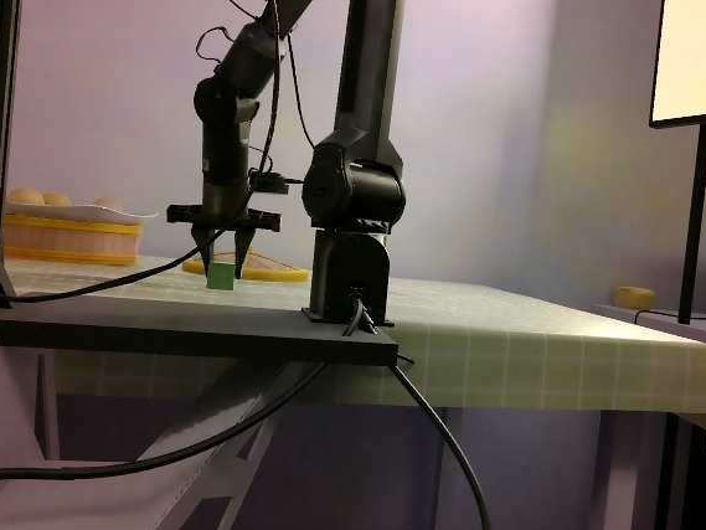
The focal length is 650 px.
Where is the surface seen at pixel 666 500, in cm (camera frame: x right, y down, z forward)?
(64.5, 48.5, 130.9)

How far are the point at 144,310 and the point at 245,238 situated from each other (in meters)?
0.281

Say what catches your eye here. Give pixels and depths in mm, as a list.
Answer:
- black wire (106,473): 413 mm
- bamboo steamer basket (34,236): 1044 mm

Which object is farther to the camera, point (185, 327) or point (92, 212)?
point (92, 212)

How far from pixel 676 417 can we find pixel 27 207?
4.136 feet

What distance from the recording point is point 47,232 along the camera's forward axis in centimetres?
104.3

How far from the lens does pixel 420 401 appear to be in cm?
49.1

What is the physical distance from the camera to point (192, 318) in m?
0.560

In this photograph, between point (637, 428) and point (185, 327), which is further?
point (637, 428)

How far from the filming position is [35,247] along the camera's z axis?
1.045 meters

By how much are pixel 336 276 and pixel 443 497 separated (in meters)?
1.068

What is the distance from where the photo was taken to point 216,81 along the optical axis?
0.768 meters

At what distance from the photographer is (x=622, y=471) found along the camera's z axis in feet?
2.711

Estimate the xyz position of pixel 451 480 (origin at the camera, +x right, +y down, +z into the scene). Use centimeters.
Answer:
(22.7, 50.0, 150.2)

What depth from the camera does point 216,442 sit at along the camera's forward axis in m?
0.450

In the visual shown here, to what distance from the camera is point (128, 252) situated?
3.703ft

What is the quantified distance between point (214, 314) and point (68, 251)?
1.845 feet
